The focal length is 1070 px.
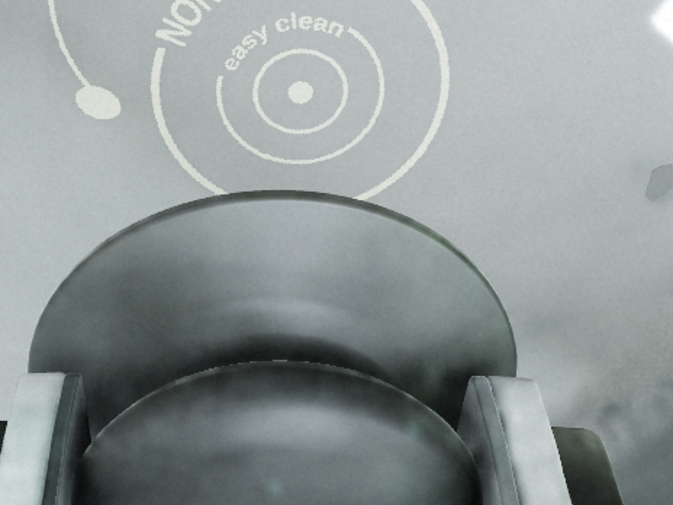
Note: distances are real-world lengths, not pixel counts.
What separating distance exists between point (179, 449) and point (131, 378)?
2.1 centimetres

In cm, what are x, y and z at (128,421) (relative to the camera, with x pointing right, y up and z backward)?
(-2.1, -1.7, -10.5)

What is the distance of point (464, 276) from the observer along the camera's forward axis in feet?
0.397

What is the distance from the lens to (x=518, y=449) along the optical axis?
11.1cm

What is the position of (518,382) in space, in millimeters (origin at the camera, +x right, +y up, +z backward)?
(20, -14, -119)

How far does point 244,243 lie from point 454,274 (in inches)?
0.94

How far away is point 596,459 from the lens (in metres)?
0.116

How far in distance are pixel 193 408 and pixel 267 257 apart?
0.020 meters

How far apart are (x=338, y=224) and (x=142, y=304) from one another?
2.3cm

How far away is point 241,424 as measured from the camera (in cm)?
10.1

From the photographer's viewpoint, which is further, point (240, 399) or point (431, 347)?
point (431, 347)

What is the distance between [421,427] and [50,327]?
0.148ft

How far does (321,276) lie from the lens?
0.116 meters

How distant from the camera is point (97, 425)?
128 mm

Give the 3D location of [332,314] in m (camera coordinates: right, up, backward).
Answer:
(0.000, -0.007, -0.118)

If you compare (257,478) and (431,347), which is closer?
(257,478)

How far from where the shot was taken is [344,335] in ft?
0.388

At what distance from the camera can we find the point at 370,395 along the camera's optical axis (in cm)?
10.4

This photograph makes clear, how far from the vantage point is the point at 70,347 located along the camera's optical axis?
4.81 inches

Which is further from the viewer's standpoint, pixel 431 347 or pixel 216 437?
pixel 431 347
